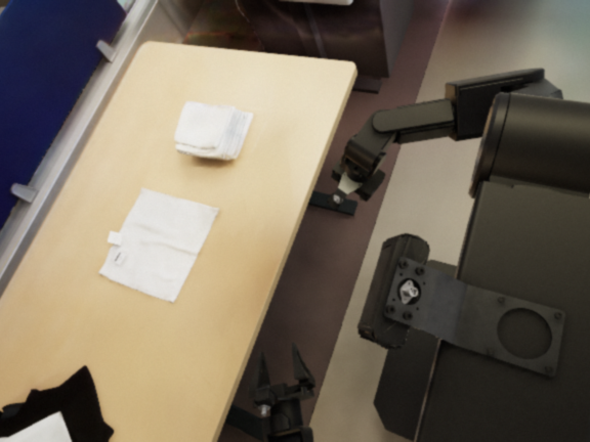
(1) Which sits in front relative to the camera, the folded towel at <209, 127> or the spot at pixel <106, 47>?
Solution: the folded towel at <209, 127>
(2) Estimate the true distance between the folded towel at <209, 127> and the white towel at <150, 253>. (Unit: feet)
Solution: ~1.4 feet
(3) What distance is the white towel at <150, 253> from the camera at? (Unit: feet)
Solution: ~3.8 feet
(4) Give me the range from the camera to the spot at pixel <133, 131>. (Unit: feet)
Solution: ~4.5 feet
(5) How far does the camera sit from the spot at pixel <341, 24>? (Unit: feet)
Solution: ~5.8 feet
(6) Could you check which is nearer to the camera, the spot at pixel <366, 410> or the spot at pixel <423, 65>?
Solution: the spot at pixel <366, 410>
